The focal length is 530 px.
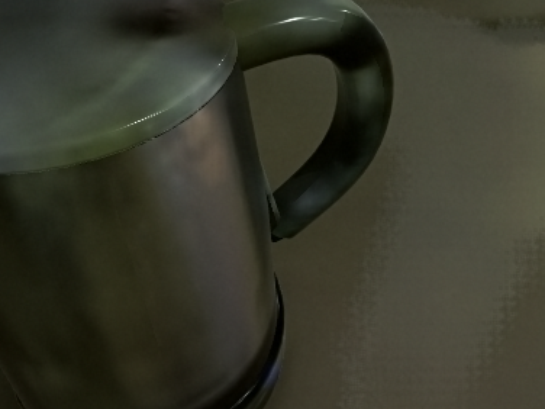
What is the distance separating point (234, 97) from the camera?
173 mm

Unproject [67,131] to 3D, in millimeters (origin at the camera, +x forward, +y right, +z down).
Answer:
(137, -54, -19)

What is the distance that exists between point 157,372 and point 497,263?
0.245 m

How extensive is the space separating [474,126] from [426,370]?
0.232m

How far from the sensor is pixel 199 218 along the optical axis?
0.575ft

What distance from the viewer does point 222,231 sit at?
18.8cm

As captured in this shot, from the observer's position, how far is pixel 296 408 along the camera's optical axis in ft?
0.970

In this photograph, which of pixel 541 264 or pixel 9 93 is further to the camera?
pixel 541 264

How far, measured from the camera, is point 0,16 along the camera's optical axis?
0.178m

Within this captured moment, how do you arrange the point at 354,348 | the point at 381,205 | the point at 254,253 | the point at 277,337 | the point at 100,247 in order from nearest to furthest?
the point at 100,247
the point at 254,253
the point at 277,337
the point at 354,348
the point at 381,205

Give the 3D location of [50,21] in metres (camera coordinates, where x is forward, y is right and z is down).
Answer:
(0.172, -0.075, -0.061)

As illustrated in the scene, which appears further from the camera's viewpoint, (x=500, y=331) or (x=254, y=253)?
(x=500, y=331)

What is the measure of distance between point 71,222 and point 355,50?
116mm

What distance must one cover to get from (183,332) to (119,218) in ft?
0.204

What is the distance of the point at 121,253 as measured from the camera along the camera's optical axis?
0.164 metres

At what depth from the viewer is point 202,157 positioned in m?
0.164

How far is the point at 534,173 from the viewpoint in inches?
16.24

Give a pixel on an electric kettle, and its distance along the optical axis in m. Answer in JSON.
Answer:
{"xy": [47, 153], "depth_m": 0.134}
